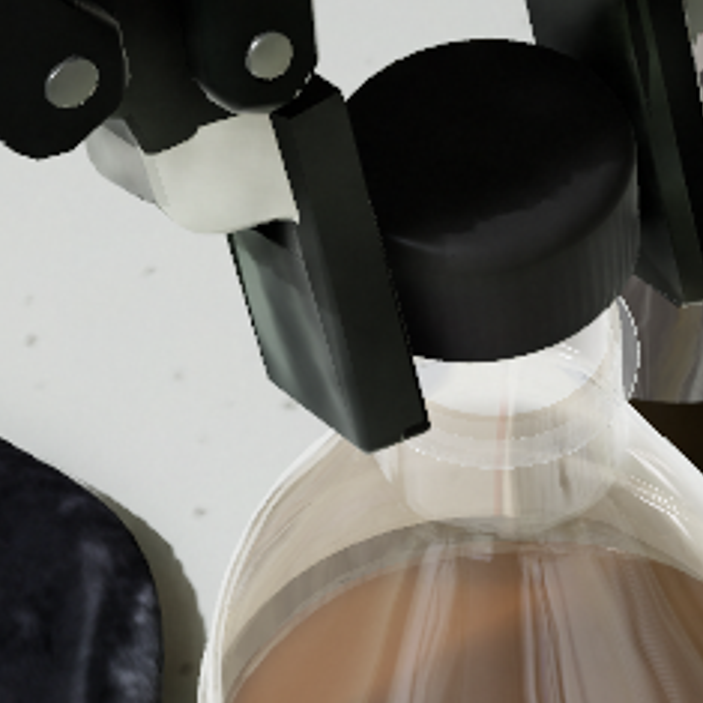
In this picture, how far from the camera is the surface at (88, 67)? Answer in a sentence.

Its depth is about 45.6 cm.

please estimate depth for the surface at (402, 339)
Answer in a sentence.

The camera is 48.5 cm from the surface at (402, 339).

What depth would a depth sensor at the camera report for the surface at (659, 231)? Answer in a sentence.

Its depth is about 49.7 cm.

